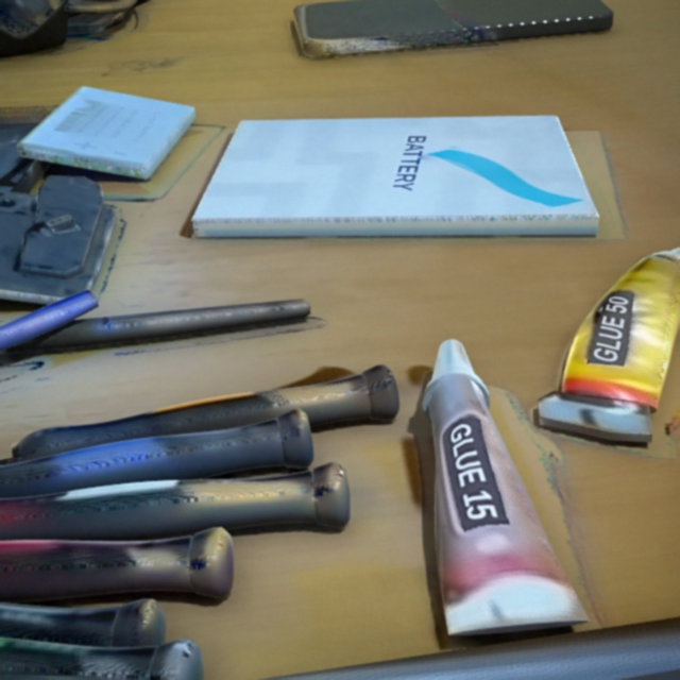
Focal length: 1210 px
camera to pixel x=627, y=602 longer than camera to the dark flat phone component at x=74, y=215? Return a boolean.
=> false
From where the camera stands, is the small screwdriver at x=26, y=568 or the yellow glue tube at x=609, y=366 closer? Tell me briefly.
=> The small screwdriver, it seems.
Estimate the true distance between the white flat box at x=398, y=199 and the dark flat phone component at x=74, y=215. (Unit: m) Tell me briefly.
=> Estimated: 0.115 metres.
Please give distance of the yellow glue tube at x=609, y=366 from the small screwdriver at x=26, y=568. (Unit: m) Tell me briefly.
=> About 0.161 metres, straight-line.
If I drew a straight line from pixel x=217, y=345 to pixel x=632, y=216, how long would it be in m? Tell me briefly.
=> The distance is about 0.157 metres.
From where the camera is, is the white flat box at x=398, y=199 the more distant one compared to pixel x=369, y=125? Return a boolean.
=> false
